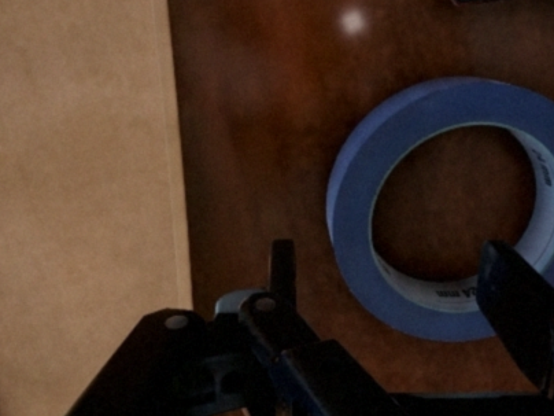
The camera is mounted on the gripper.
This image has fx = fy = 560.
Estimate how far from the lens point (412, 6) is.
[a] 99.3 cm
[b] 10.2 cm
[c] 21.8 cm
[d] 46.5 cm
[c] 21.8 cm
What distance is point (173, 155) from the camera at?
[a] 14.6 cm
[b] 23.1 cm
[b] 23.1 cm
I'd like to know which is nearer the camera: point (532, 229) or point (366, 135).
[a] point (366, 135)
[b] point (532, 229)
[a] point (366, 135)
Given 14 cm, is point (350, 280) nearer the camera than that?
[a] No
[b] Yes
[a] No
